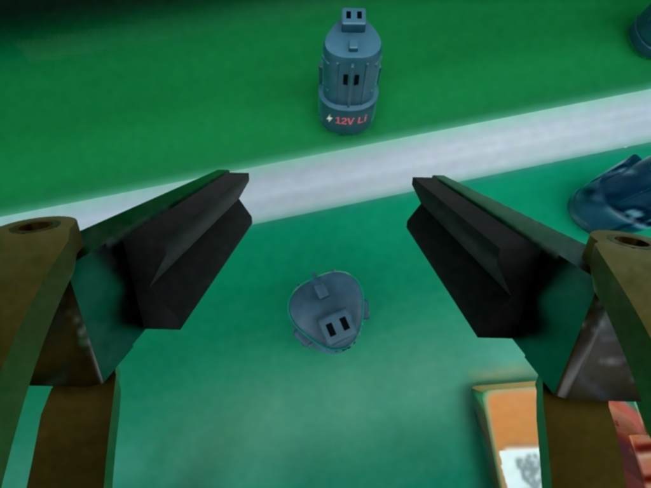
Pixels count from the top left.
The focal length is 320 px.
<question>I want to know how far pixel 640,19 is from the camera. Tell me briefly.</question>
<answer>The camera is separated from pixel 640,19 by 27.5 cm.</answer>
<question>Pixel 640,19, left of the hand or right of it? Tell me briefly.</question>
<answer>To reach pixel 640,19, the hand has to go right.</answer>
<question>what sideways move puts the gripper in line with pixel 351,41? Tell me briefly.</question>
<answer>The left-right offset of pixel 351,41 with respect to the end effector is 1.2 cm right.</answer>
<question>how far pixel 348,59 from gripper fingers
Tell me briefly.</question>
<answer>Straight-line range from the fingertips to pixel 348,59: 11.3 cm.</answer>
